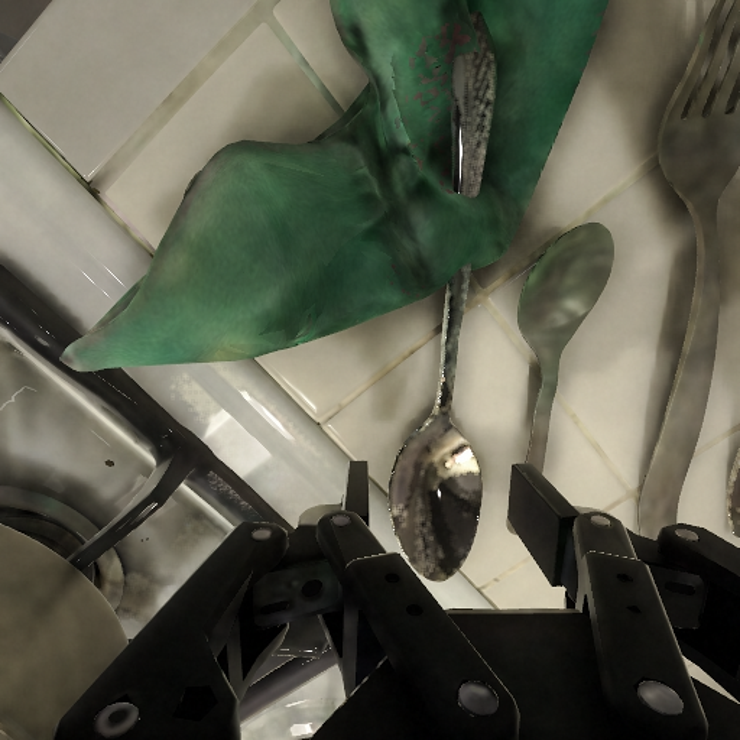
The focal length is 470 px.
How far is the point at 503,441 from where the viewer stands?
19.3cm

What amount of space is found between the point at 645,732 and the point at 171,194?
0.578 feet

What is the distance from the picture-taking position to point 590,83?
15.0 cm

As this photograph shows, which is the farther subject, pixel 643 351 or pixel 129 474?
pixel 129 474

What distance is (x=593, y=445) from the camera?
195mm

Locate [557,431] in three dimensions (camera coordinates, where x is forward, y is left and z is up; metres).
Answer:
(0.192, -0.076, -0.025)

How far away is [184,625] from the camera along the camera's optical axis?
0.266 ft

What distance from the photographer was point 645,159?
0.519 ft

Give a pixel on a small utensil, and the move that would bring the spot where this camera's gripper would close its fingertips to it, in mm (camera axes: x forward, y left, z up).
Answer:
(581, 268), offset (-6, -48, 74)

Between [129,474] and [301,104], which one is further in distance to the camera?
[129,474]

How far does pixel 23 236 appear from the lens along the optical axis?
0.17 metres

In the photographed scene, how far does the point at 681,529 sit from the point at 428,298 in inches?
4.01

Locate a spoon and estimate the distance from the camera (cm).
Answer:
(444, 492), 19.6 cm

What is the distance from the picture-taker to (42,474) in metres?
0.23

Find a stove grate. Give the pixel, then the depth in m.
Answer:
[214, 477], 0.202 m

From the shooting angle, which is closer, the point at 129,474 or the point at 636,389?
the point at 636,389

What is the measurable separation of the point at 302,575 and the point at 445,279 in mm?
98

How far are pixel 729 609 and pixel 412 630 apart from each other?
0.272 ft

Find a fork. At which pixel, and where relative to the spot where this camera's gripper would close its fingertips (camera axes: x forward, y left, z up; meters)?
[693,152], offset (-0.012, -0.082, 0.111)

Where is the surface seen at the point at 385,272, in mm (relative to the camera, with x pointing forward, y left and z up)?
(146, -5, 30)

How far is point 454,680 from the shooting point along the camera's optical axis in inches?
2.63

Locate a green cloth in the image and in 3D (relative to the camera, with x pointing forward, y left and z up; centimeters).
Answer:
(323, 262), at (12.3, 1.2, 2.8)
